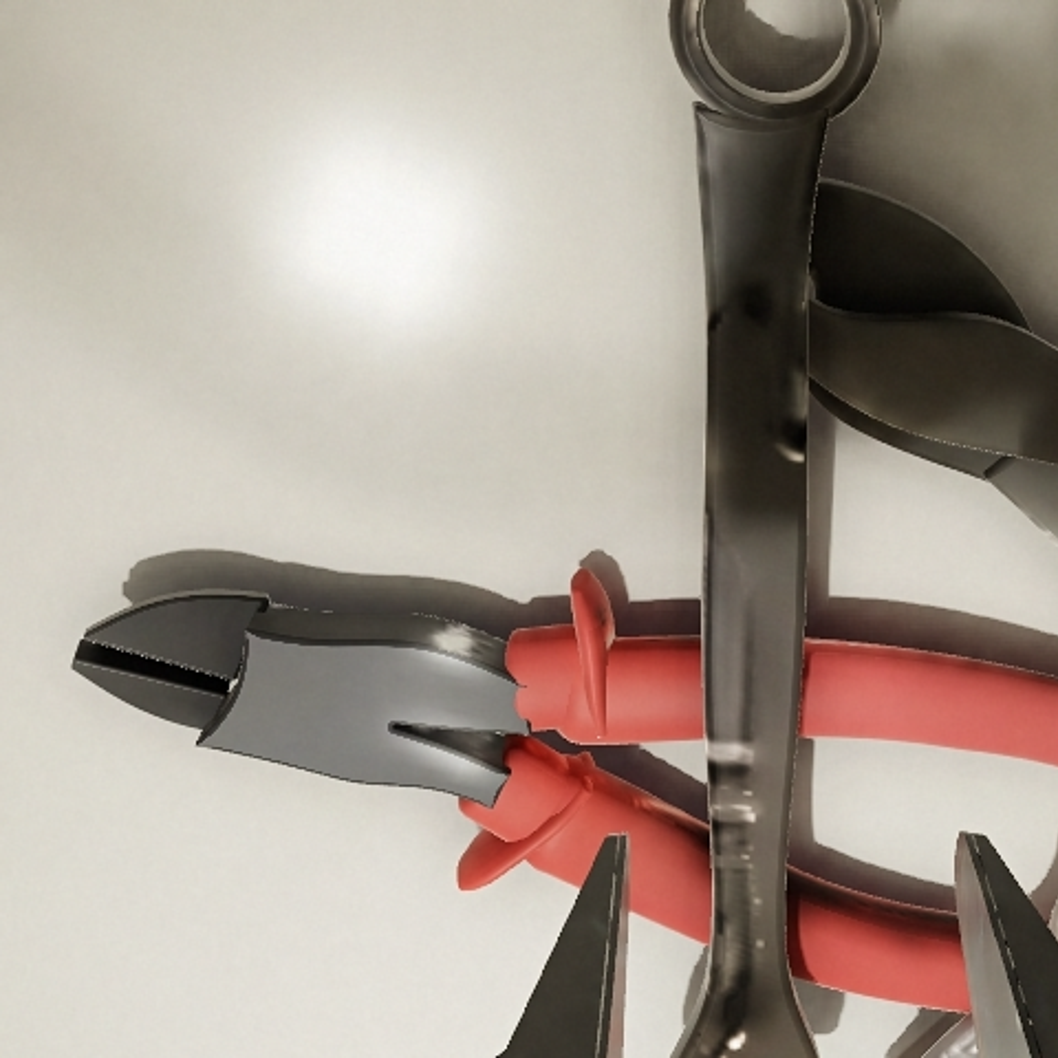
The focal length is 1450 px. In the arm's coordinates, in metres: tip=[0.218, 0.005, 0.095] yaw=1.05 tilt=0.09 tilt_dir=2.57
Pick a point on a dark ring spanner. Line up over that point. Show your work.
Dark ring spanner: pixel (754, 986)
Where the gripper would land: (768, 586)
Error right in the image ≈ -0.001 m
Error up in the image ≈ -0.061 m
Image right, in the arm's axes = (cos(yaw), sin(yaw)) = (cos(1.05), sin(1.05)) = (0.498, 0.867)
Image up, in the arm's axes = (-sin(yaw), cos(yaw)) = (-0.867, 0.498)
Move = error right · image right + error up · image up = -0.001 · (0.498, 0.867) + (-0.061) · (-0.867, 0.498) = (0.052, -0.031) m
New position = tip + move = (0.218, 0.005) + (0.052, -0.031) = (0.270, -0.026) m
Length of the move = √(0.052² + (-0.031)²) = 0.061 m
Lined up to begin with (within 0.02 m)? 0.061 ≥ 0.02, so no
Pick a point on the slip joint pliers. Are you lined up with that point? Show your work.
Slip joint pliers: pixel (895, 303)
Where the gripper would land: (768, 586)
Error right in the image ≈ 0.014 m
Error up in the image ≈ 0.031 m
Image right, in the arm's axes = (cos(yaw), sin(yaw)) = (cos(1.05), sin(1.05)) = (0.498, 0.867)
Image up, in the arm's axes = (-sin(yaw), cos(yaw)) = (-0.867, 0.498)
Move = error right · image right + error up · image up = 0.014 · (0.498, 0.867) + 0.031 · (-0.867, 0.498) = (-0.020, 0.028) m
New position = tip + move = (0.218, 0.005) + (-0.020, 0.028) = (0.198, 0.033) m
Length of the move = √((-0.020)² + 0.028²) = 0.034 m
Lined up (within 0.02 m)? 0.034 ≥ 0.02, so no
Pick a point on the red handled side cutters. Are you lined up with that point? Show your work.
Red handled side cutters: pixel (311, 695)
Where the gripper would land: (768, 586)
Error right in the image ≈ -0.057 m
Error up in the image ≈ -0.018 m
Image right, in the arm's axes = (cos(yaw), sin(yaw)) = (cos(1.05), sin(1.05)) = (0.498, 0.867)
Image up, in the arm's axes = (-sin(yaw), cos(yaw)) = (-0.867, 0.498)
Move = error right · image right + error up · image up = -0.057 · (0.498, 0.867) + (-0.018) · (-0.867, 0.498) = (-0.013, -0.058) m
New position = tip + move = (0.218, 0.005) + (-0.013, -0.058) = (0.205, -0.053) m
Length of the move = √((-0.013)² + (-0.058)²) = 0.059 m
Lined up (within 0.02 m)? 0.059 ≥ 0.02, so no
